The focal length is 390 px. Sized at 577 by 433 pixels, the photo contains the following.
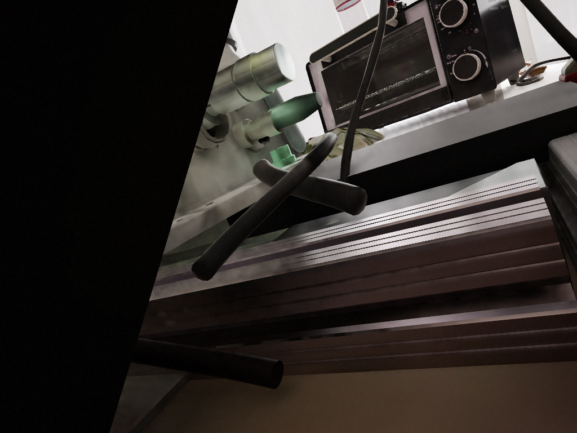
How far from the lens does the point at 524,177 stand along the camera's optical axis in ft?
0.378

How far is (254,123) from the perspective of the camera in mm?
240

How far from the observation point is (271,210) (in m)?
0.128

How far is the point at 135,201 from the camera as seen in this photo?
7.2cm

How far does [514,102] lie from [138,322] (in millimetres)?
204

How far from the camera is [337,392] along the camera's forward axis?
4.50 inches

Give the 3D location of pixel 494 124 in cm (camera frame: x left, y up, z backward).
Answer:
(-8.6, 3.8, -16.3)

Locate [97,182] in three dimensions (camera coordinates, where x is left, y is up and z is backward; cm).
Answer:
(3.3, 0.6, -6.7)

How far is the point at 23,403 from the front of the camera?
0.071m

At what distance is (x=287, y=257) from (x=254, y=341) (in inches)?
1.23

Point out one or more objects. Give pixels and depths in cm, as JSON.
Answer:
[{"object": "power cord", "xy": [536, 79], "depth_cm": 66.8}]

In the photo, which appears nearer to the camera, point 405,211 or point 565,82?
point 405,211

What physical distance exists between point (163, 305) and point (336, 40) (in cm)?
73.0

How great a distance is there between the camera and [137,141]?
6.9cm

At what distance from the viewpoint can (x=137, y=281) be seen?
0.076 metres

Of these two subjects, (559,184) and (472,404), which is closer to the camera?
(472,404)

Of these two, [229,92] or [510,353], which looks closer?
[510,353]
